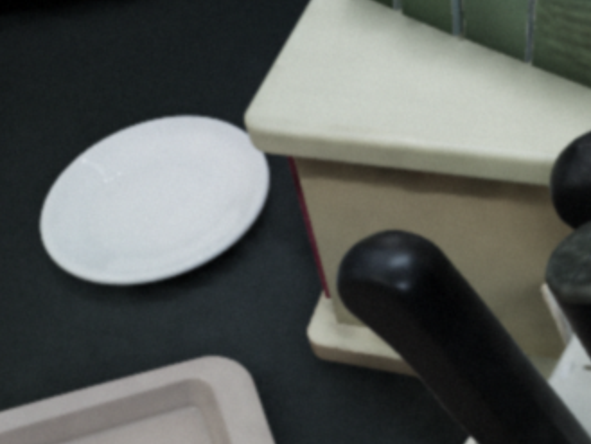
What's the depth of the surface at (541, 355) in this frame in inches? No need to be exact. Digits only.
10
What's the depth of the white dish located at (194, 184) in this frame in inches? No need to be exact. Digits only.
14
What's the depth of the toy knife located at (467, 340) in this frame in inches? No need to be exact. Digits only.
5
